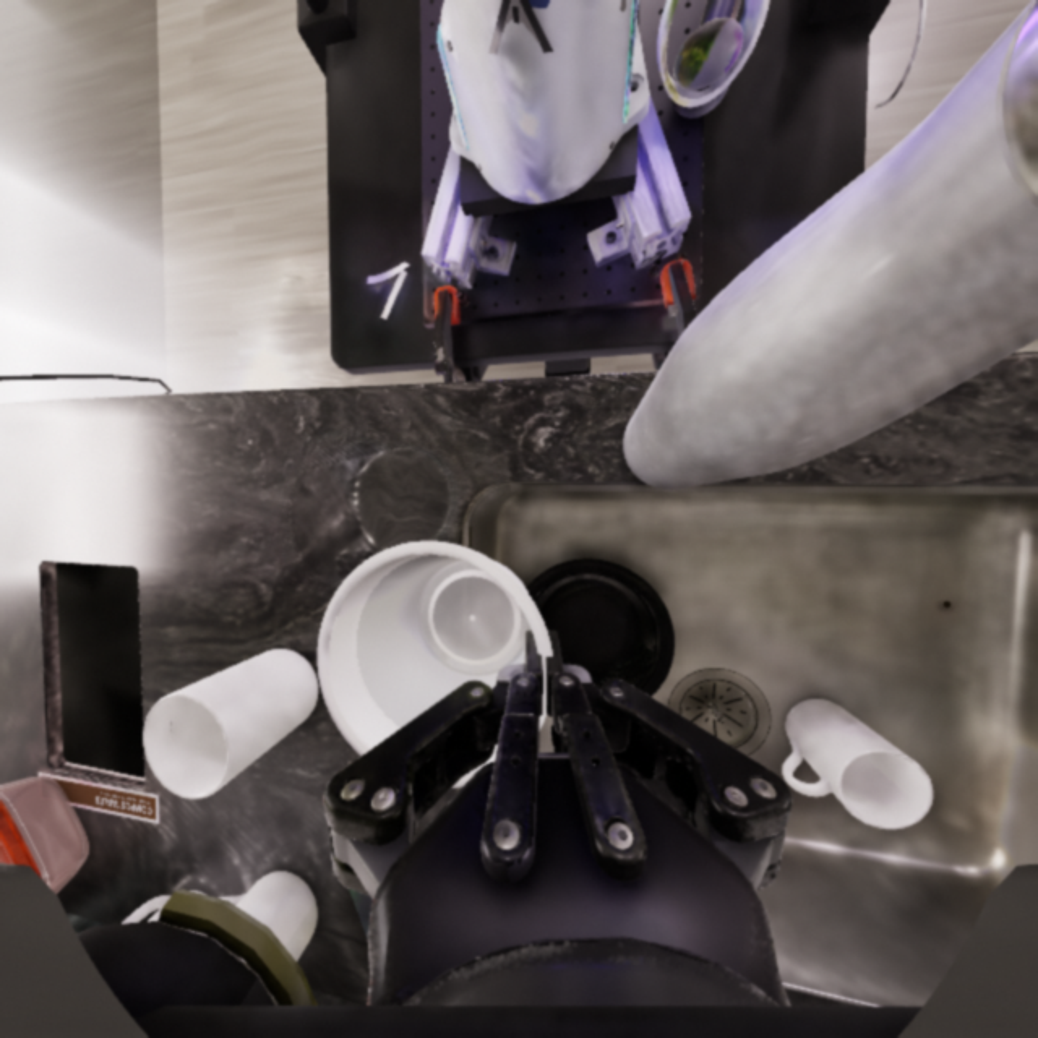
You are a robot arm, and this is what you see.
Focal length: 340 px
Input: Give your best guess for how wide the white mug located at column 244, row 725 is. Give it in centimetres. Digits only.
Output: 7.4
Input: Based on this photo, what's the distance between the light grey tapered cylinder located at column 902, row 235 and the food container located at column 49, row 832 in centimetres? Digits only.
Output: 74.6
